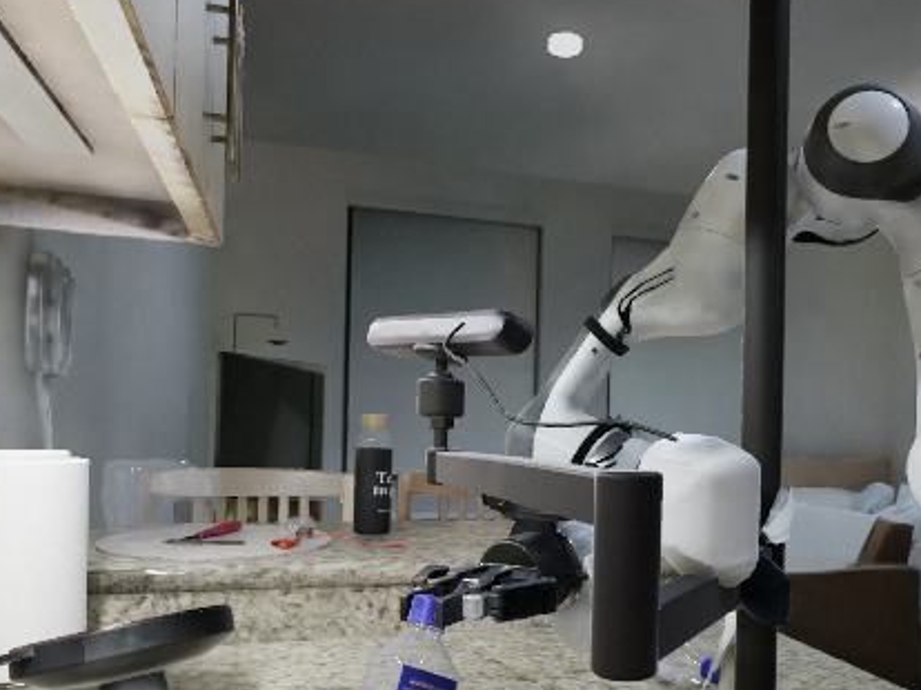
Operator: How much length does the clear plastic container have? [meters] Just the number.
Robot: 0.20
Operator: In the real world, how wide is the clear plastic container? [meters] Just the number.
Robot: 0.14
Operator: How far is the clear plastic container at pixel (163, 504) away from the cabinet door at pixel (187, 12)? [meters] Just the number.
Robot: 0.91
